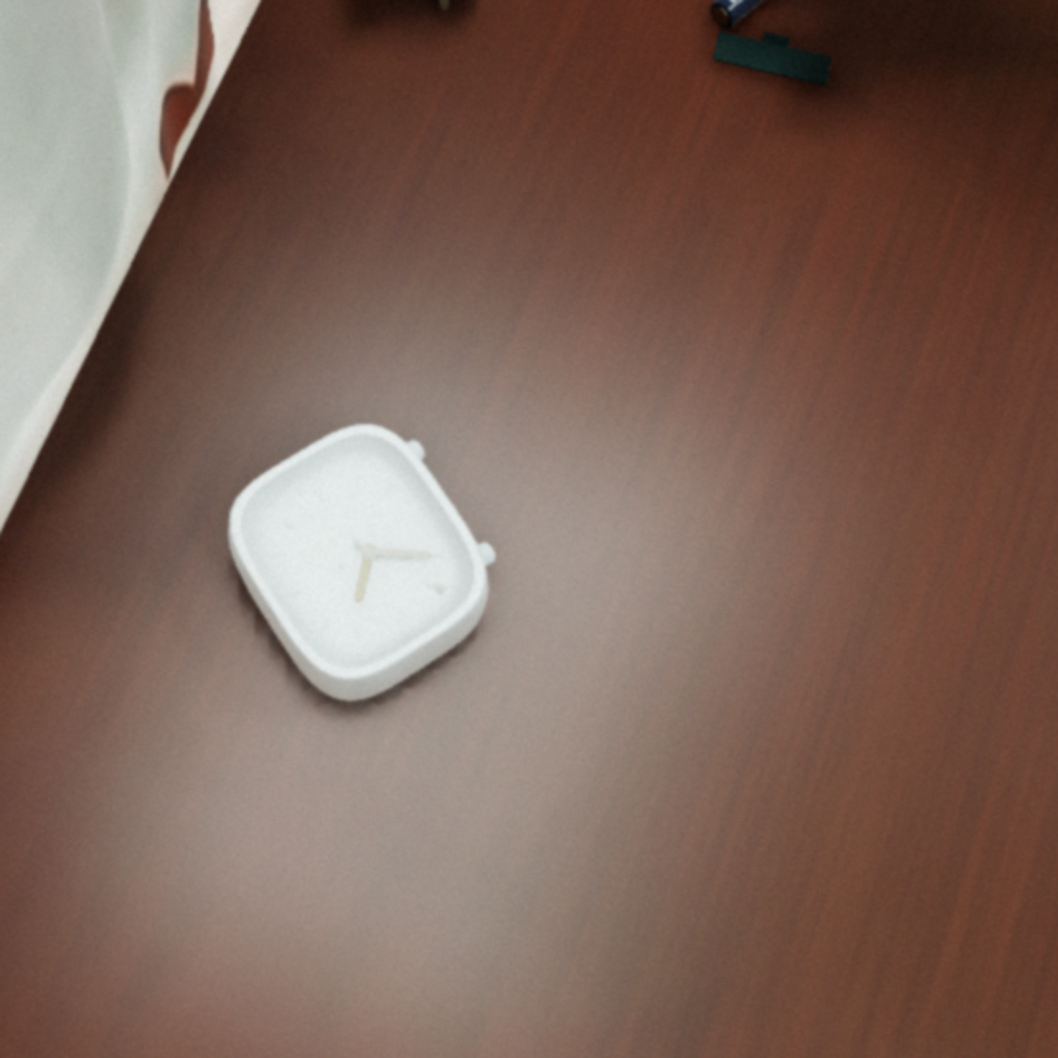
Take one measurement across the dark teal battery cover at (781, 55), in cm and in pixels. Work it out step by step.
True span ≈ 5.3 cm
Edge pixels: (717, 41), (830, 67)
Span in pixels = √((830 - 717)² + (67 - 41)²) = 116 px
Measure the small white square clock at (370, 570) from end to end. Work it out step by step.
True span ≈ 9.5 cm
Edge pixels: (293, 454), (431, 662)
Span in pixels = √((431 - 293)² + (662 - 454)²) = 250 px
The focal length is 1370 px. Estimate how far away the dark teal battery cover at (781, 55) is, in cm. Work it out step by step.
Distance = focal length × true span / span in pixels = 1370 × 5.3 / 116 = 62.6 cm
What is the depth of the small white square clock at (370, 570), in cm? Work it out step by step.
Distance = focal length × true span / span in pixels = 1370 × 9.5 / 250 = 52.1 cm
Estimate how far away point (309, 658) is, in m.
0.501
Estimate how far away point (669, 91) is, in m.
0.625
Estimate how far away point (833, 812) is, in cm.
53.5
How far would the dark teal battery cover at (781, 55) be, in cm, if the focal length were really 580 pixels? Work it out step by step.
Distance = focal length × true span / span in pixels = 580 × 5.3 / 116 = 26.5 cm
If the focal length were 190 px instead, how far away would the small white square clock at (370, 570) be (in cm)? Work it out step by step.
Distance = focal length × true span / span in pixels = 190 × 9.5 / 250 = 7.2 cm
